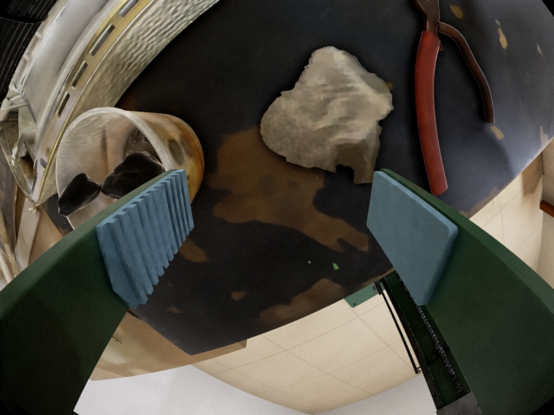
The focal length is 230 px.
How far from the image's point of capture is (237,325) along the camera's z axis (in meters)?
0.277

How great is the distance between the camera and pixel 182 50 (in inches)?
5.97

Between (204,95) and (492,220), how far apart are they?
5.577ft

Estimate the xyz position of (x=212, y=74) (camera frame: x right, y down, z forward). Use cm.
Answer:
(-5.2, -10.7, 16.2)

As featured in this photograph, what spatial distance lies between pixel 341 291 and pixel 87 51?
330 millimetres

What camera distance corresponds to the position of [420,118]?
0.534 ft

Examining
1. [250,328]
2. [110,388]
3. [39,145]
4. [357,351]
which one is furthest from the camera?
[357,351]

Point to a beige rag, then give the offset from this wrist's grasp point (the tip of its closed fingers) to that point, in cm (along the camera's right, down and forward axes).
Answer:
[305, 119], offset (1.9, -5.8, 6.8)

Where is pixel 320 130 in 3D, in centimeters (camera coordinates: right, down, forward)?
(3.0, -5.4, 15.5)

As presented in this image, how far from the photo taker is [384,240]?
7.1cm

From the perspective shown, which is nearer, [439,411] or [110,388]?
[439,411]

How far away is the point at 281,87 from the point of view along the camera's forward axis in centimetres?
16.6

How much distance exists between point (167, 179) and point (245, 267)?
181 millimetres

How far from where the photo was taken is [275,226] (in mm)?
216

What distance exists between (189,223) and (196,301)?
0.717 ft

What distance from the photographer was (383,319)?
1349 millimetres

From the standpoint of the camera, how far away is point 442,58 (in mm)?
145

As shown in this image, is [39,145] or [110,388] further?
[110,388]
